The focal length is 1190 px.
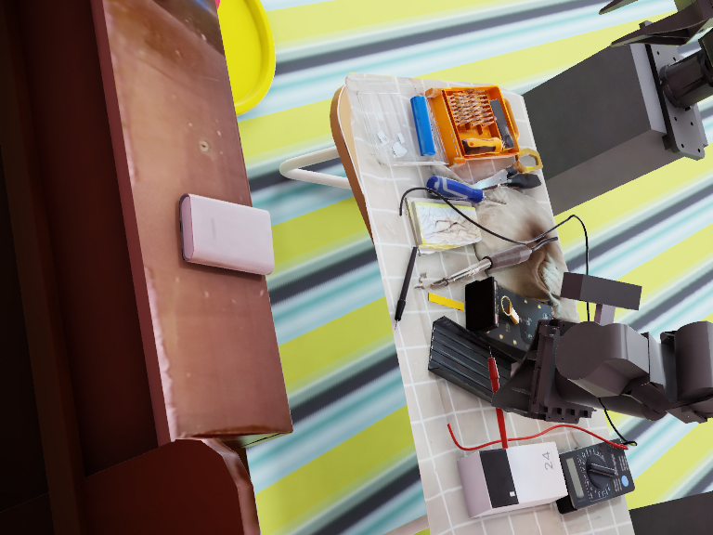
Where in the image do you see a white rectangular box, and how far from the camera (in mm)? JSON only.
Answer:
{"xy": [529, 482], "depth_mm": 1276}

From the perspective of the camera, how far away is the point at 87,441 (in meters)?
1.133

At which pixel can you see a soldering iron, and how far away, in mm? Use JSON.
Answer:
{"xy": [489, 260], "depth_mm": 1370}

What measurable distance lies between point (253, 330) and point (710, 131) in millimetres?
1533

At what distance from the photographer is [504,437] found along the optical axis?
1243mm

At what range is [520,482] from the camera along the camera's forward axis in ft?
4.153

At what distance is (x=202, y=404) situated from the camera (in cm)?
105.0

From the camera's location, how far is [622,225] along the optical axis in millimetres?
2037

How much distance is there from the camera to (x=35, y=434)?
120.6 centimetres

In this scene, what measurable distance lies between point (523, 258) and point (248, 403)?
464 millimetres

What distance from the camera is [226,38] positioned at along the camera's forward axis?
1531mm

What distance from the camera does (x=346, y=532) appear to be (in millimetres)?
1402

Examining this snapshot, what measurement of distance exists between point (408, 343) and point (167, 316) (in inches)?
12.11

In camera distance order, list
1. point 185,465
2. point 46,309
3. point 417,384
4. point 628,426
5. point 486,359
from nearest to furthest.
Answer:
point 185,465 < point 46,309 < point 417,384 < point 486,359 < point 628,426

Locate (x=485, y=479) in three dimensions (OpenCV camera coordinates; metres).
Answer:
(0.133, 0.220, 1.230)

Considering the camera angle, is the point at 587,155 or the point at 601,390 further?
the point at 587,155

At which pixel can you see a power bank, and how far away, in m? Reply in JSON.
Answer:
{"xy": [226, 247], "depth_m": 1.098}

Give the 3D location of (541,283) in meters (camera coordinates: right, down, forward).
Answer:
(0.225, 0.020, 1.439)

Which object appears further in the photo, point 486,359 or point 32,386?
point 486,359

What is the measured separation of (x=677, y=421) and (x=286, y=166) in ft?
2.822
